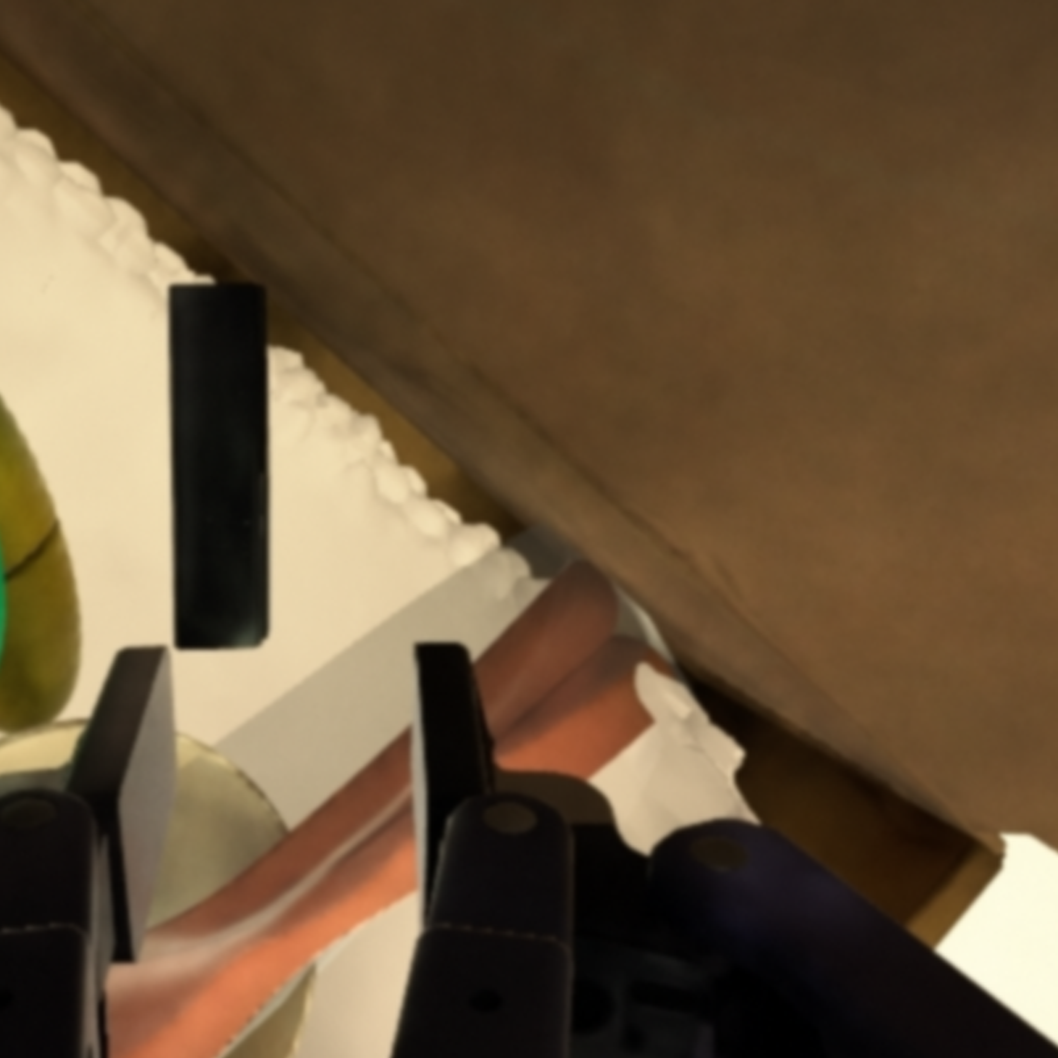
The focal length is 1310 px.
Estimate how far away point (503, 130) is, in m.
0.147
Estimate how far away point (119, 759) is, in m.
0.136
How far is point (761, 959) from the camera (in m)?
0.106
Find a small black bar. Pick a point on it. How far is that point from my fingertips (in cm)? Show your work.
Where the fingertips would meet: pixel (293, 714), depth: about 16.8 cm
Small black bar: pixel (222, 464), depth: about 24.1 cm
Forward = object depth - fingertip depth = 24.1 - 16.8 = 7.3 cm
Right of the fingertips: about -1.7 cm
Down from the fingertips: about -3.6 cm
Straight-line distance = sqrt(forward^2 + right^2 + down^2) = sqrt(7.3^2 + (-1.7)^2 + (-3.6)^2) = 8.3 cm
